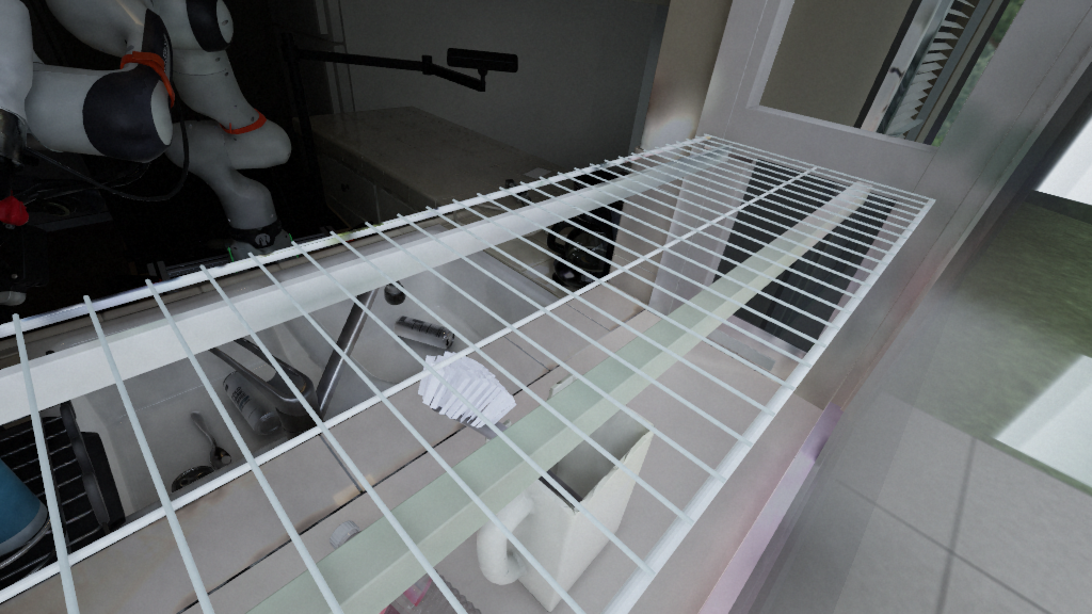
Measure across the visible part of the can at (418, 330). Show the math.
Actual span ≈ 16.3 cm
Endpoints: (393, 323), (453, 340)
Span in the image = √((453 - 393)² + (340 - 323)²) = 62 px
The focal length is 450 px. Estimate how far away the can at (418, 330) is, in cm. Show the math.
Distance = focal length × actual span / span in the image = 450 × 16.3 / 62 = 118.3 cm
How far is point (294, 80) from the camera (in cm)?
136.7
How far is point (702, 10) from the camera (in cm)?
62.6
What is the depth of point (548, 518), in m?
0.351
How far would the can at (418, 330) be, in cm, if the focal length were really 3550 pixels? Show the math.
Distance = focal length × actual span / span in the image = 3550 × 16.3 / 62 = 933.3 cm
